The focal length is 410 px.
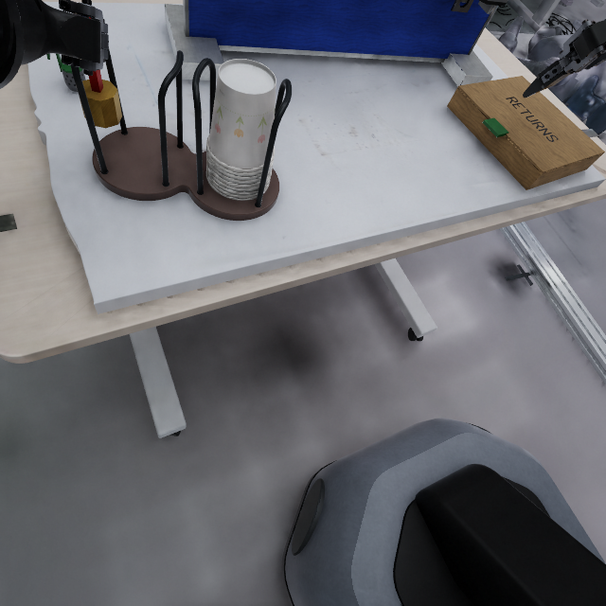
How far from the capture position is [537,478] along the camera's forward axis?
746 millimetres

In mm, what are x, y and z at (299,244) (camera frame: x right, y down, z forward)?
(-4, -65, 462)

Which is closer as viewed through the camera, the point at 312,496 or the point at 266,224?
the point at 266,224

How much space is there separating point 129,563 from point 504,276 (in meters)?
1.344

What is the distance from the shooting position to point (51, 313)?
15.05 inches

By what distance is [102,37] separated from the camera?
0.302 metres

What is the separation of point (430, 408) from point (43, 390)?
3.095ft

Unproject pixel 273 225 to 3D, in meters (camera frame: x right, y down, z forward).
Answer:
(-0.034, -0.088, 0.467)

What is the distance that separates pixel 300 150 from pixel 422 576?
0.647 m

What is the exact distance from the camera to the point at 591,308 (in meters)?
1.433

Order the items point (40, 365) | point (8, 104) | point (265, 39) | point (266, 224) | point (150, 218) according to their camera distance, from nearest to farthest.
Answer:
point (150, 218)
point (266, 224)
point (8, 104)
point (265, 39)
point (40, 365)

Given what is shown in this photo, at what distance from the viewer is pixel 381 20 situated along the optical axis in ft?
2.081

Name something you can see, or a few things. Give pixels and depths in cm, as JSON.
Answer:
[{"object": "box", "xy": [558, 149], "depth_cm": 61.9}, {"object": "dark brown cup holder", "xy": [136, 166], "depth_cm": 45.3}]

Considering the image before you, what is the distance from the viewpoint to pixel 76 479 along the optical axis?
0.844 meters

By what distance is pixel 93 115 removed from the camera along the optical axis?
0.403 metres

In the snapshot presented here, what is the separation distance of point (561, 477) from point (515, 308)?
20.46 inches

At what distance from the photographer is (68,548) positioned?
785 millimetres

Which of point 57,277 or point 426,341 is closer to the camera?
point 57,277
